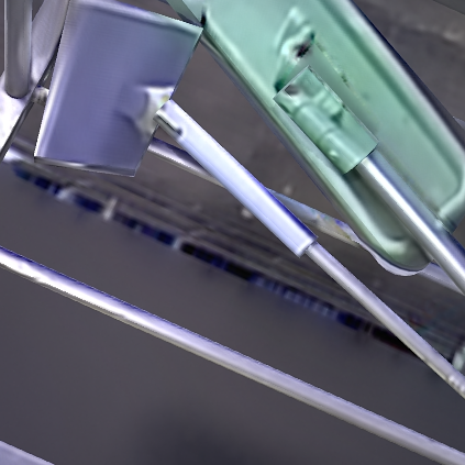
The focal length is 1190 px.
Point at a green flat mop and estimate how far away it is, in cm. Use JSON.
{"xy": [403, 213], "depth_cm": 79.3}
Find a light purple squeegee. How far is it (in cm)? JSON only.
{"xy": [125, 102], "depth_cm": 80.1}
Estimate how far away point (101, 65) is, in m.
0.81
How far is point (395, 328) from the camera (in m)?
0.78
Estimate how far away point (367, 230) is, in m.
0.79
